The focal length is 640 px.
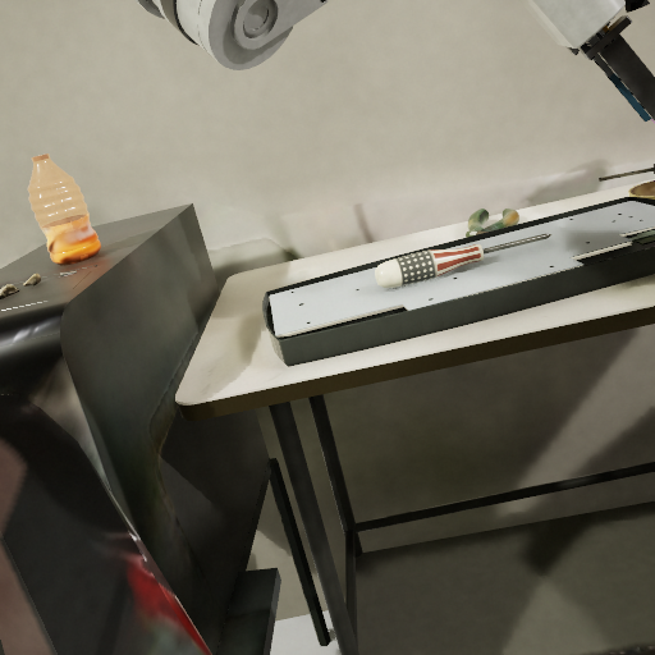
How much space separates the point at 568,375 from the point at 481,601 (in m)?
0.384

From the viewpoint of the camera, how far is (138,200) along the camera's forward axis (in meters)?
0.920

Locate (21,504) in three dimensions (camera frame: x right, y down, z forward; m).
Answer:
(-0.243, 0.141, 0.508)

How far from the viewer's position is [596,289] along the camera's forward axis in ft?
1.967

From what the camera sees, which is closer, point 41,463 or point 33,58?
point 41,463

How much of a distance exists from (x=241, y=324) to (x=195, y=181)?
0.289 meters

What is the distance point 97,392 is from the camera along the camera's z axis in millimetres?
532

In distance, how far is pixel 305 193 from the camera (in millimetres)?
926

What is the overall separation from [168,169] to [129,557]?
563 mm

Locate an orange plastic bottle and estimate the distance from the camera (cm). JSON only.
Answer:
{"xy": [71, 216], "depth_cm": 63.5}

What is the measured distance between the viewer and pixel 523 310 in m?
0.596

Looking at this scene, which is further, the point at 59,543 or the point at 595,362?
the point at 595,362

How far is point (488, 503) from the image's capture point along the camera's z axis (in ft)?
3.394

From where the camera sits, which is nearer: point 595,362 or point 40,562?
point 40,562

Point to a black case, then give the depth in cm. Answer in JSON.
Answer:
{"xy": [488, 303], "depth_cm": 58.5}

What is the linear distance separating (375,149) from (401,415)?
0.433 m

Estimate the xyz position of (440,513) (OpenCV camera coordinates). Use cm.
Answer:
(18.4, 30.2, 103.8)

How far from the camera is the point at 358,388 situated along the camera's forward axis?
1046mm

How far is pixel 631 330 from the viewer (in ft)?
3.371
